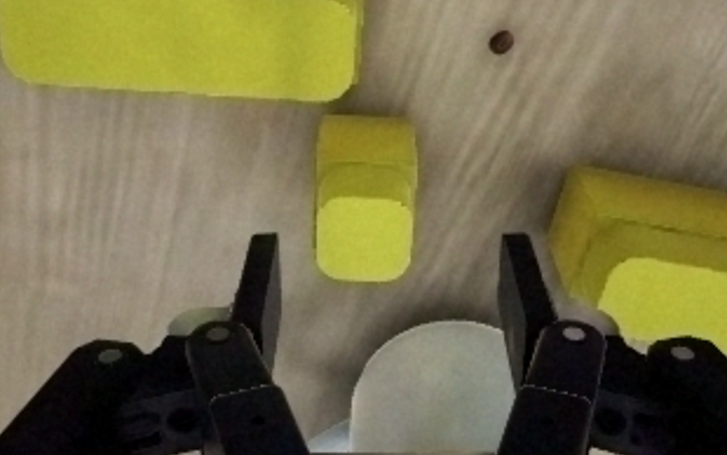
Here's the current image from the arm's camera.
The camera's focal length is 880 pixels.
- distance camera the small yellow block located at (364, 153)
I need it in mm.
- Its depth is about 267 millimeters.
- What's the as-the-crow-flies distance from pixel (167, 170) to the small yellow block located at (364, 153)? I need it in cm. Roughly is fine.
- About 8 centimeters apart.
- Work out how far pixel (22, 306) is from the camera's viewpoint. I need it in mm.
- Depth: 334 millimeters.
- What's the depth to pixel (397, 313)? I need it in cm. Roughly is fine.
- Depth: 33 centimeters.
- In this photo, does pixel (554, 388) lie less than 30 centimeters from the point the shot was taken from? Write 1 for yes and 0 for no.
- 1
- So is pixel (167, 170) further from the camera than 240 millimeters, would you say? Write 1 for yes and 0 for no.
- 1
